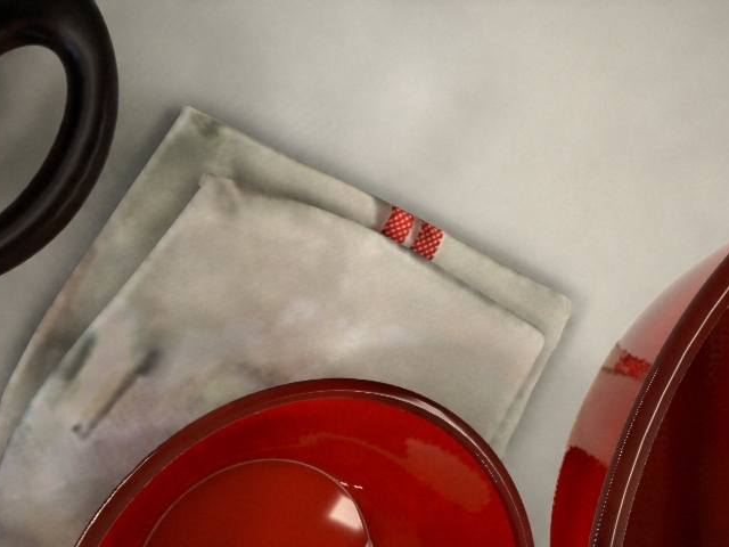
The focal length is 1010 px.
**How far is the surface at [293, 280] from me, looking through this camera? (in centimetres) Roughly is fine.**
The camera is 33 centimeters from the surface at [293, 280].

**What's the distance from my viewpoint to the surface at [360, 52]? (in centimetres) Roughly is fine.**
That's 36 centimeters.

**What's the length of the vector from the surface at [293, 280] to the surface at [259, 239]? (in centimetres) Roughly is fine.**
Around 2 centimeters, point to point.

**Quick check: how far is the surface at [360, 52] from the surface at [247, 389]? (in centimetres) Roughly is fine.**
~12 centimeters

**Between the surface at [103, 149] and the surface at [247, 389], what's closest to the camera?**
The surface at [103, 149], it seems.

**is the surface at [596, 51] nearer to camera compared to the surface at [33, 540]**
No

